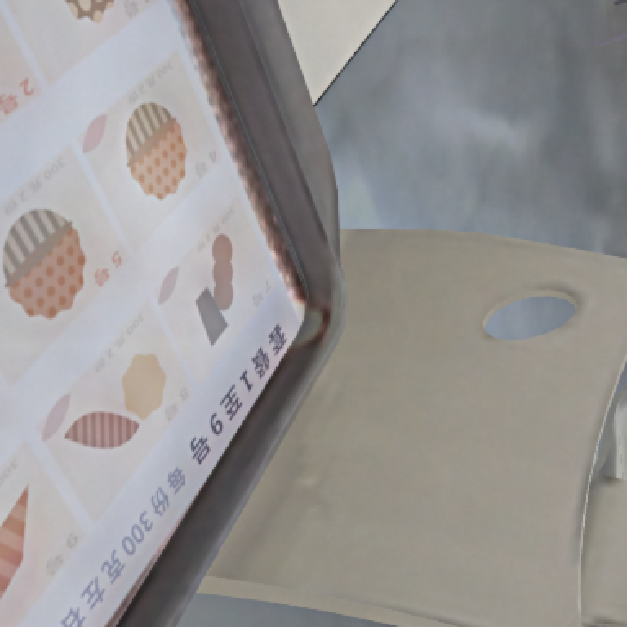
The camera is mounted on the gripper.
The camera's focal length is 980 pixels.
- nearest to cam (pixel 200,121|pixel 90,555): pixel 90,555
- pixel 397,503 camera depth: 0.644 m
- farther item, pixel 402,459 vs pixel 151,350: pixel 402,459
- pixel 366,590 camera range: 0.586 m
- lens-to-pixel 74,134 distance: 0.366 m
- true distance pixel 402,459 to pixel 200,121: 0.322 m
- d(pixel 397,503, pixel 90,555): 0.308 m
